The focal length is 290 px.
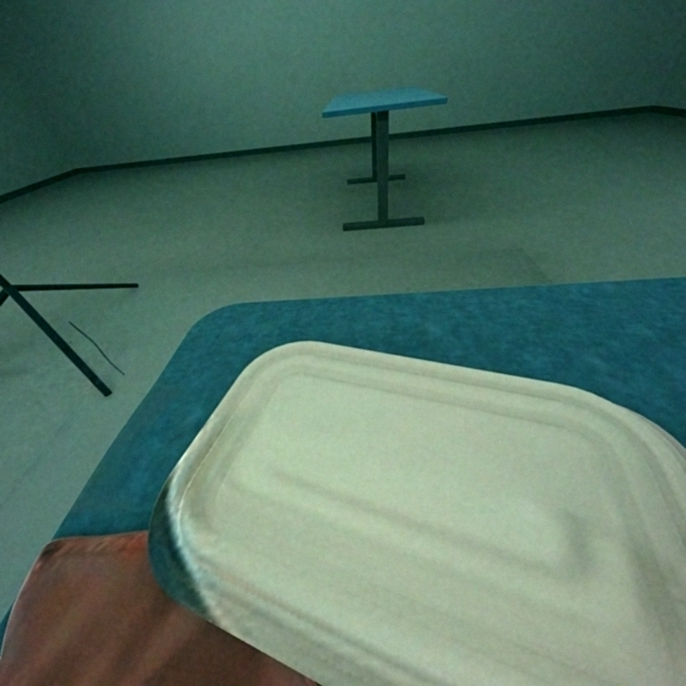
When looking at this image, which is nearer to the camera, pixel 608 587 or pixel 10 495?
pixel 608 587

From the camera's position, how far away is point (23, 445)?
1067 mm

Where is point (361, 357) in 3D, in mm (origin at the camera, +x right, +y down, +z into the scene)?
(11, 9, 180)

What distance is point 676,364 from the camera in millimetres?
195

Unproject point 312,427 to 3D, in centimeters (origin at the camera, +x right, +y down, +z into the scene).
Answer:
(-1.5, 4.2, 14.5)

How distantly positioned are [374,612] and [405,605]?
1.1 cm

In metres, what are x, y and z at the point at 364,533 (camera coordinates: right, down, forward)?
(0.008, 0.072, 0.110)

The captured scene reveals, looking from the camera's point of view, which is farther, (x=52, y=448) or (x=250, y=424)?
(x=52, y=448)

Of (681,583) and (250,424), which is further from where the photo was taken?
(250,424)

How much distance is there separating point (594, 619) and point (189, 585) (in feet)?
0.43

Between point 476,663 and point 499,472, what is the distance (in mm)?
60

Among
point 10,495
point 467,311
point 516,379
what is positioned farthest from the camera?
point 10,495

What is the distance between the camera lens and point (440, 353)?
22.3 cm

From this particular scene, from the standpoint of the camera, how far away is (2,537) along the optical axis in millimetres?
841

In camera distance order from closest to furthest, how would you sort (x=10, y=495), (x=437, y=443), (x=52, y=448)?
(x=437, y=443), (x=10, y=495), (x=52, y=448)

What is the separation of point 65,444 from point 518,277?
6.931 ft

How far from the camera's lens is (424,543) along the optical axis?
10.6 cm

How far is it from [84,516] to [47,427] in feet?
4.56

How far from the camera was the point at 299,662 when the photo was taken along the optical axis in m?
0.09

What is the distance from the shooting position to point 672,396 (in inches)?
7.03

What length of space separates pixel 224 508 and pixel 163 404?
124mm

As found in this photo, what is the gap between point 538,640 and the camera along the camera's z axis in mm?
86

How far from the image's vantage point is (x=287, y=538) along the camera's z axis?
112mm
